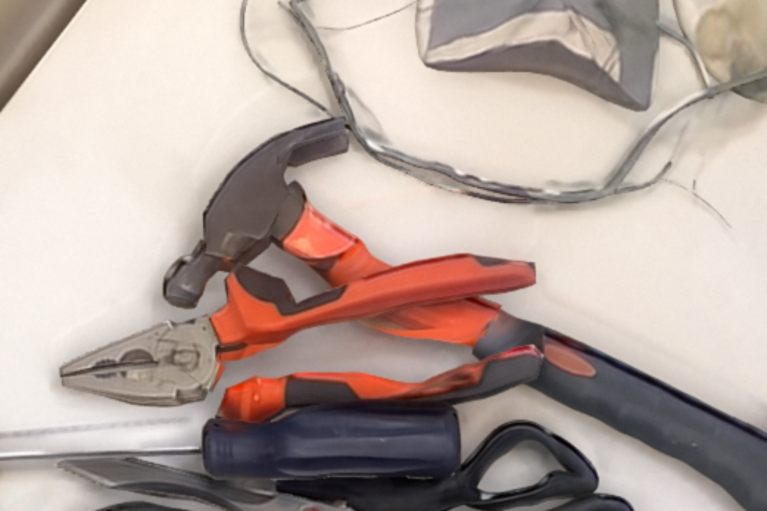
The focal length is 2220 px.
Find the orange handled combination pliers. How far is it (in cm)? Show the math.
Pixel: (186, 351)
Opposite edges: (63, 386), (431, 257)
Size in the image = √((431 − 63)² + (386 − 257)²) = 390 px
Actual size ≈ 16.8 cm
Distance = focal length × actual size ÷ size in the image = 2220 × 16.8 ÷ 390 = 95.6 cm
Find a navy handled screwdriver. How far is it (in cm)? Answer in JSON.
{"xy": [320, 436], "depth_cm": 91.8}
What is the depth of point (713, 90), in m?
0.998
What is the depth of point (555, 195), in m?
0.981
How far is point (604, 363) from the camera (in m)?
0.934
